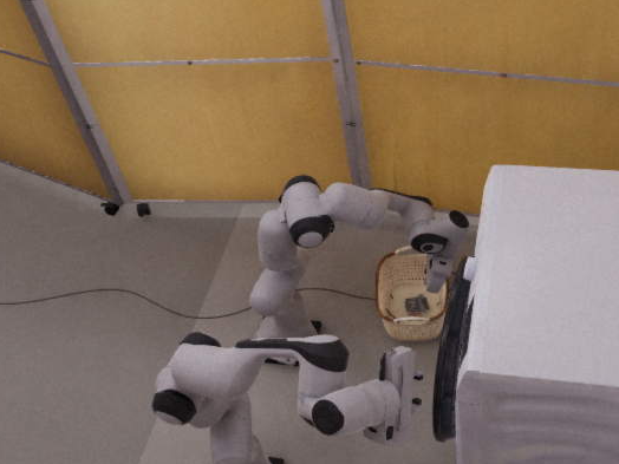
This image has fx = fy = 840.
Measured from the camera, the white washing machine at [608, 403] is 1.7 m away.
The spot at [536, 122] sits 2.5 m from the camera.
Given the spot at [328, 433] and the spot at [83, 121], the farther one from the lens is the spot at [83, 121].
The spot at [482, 402] appears at a camera distance of 1.8 m.
The spot at [56, 445] is at a depth of 2.7 m.
